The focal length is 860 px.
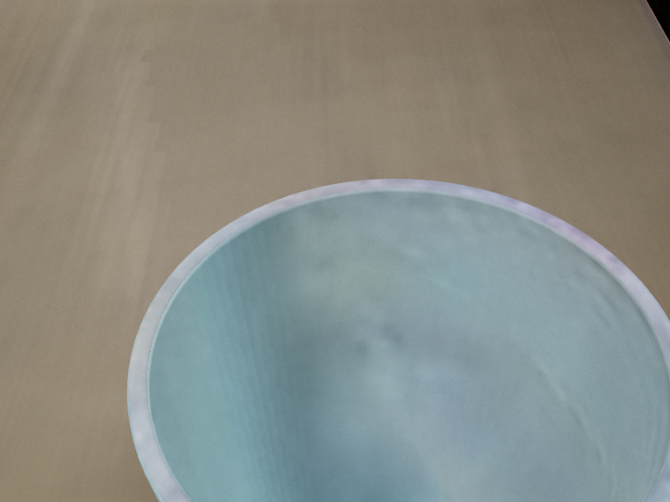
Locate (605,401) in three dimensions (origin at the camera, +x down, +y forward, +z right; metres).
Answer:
(0.024, 0.141, 0.043)

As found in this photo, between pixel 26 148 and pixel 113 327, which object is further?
pixel 26 148

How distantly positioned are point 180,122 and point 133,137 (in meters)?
0.019

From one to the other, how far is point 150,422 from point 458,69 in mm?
280

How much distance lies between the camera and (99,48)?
382 millimetres

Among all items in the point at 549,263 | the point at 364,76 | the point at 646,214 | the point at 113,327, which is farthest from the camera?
the point at 364,76

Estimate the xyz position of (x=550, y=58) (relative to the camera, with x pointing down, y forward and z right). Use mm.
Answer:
(-81, 368, 91)

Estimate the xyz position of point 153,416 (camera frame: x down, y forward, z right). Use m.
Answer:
(0.022, 0.116, -0.025)

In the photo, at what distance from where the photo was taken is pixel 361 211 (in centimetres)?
15.0

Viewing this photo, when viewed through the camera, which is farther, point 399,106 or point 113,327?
point 399,106

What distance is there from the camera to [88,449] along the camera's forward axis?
0.758 ft

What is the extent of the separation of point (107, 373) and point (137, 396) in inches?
5.53

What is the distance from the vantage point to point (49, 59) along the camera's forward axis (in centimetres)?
37.6

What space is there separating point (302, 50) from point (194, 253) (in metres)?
0.256

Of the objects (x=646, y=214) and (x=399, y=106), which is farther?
(x=399, y=106)

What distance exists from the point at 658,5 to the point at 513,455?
1.508 feet

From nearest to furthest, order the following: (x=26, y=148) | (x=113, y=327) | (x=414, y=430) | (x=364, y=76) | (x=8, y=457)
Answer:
(x=414, y=430) → (x=8, y=457) → (x=113, y=327) → (x=26, y=148) → (x=364, y=76)

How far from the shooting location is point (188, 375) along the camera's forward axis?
0.139 metres

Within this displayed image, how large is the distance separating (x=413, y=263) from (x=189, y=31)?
0.877 ft

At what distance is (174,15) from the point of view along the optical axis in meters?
0.402

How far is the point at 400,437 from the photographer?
0.191 m

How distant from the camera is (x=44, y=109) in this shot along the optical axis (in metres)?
0.348

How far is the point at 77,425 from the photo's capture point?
236 mm
